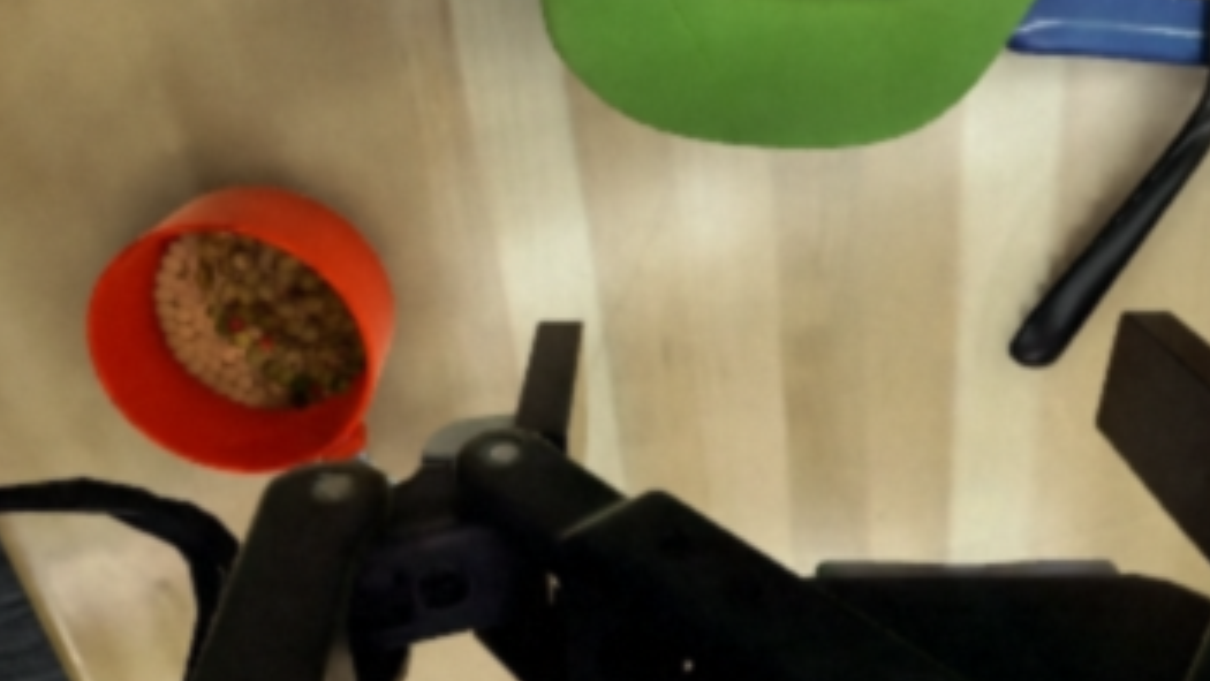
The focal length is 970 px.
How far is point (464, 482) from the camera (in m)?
0.11
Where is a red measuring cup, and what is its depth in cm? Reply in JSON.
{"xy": [188, 402], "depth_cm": 27.9}
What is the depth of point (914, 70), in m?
0.18
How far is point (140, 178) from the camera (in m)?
0.27
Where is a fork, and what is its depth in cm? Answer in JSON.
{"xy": [1059, 323], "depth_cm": 28.6}
